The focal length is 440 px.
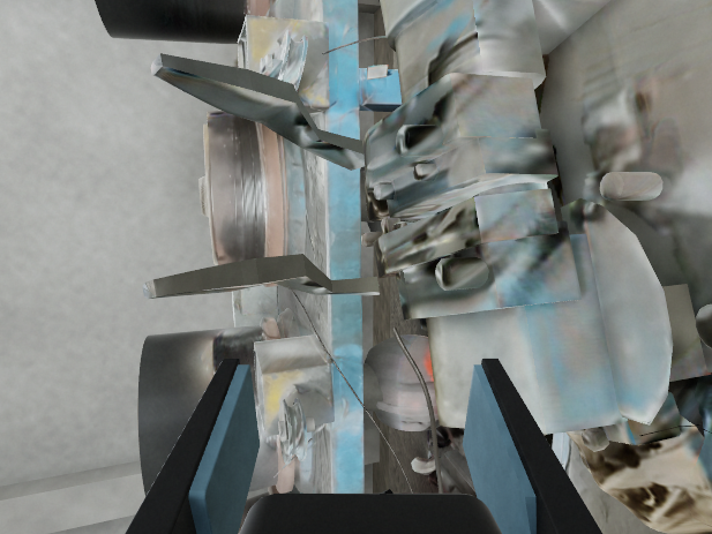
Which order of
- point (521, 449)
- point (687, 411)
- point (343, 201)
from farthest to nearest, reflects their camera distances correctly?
point (343, 201), point (687, 411), point (521, 449)

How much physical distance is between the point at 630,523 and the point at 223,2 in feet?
6.224

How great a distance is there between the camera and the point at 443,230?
0.214 meters

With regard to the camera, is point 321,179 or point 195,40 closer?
point 321,179

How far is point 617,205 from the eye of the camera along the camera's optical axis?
0.873 ft

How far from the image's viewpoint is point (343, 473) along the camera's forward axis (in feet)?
3.992

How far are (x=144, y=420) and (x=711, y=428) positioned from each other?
1.416 m

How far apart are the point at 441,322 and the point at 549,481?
0.157 metres

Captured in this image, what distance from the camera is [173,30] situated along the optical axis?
4.316 feet

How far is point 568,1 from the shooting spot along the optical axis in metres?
0.257

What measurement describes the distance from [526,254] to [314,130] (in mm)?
114

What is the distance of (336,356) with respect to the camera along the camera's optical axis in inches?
44.87

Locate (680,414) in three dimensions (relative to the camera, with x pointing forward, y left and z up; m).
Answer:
(0.227, -0.166, -0.076)

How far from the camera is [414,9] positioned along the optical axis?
25.2 centimetres

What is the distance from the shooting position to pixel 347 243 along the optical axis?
1.088 m

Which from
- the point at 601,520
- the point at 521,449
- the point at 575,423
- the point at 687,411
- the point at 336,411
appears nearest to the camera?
the point at 521,449

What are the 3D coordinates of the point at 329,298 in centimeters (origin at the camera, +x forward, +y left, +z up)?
(110.5, 6.6, -7.8)

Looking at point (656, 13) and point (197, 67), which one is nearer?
point (197, 67)

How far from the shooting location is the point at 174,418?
1346mm

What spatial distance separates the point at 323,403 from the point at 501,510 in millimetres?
1060

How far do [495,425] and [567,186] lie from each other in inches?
9.87

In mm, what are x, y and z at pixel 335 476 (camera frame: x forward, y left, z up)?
(1211, 56, -574)
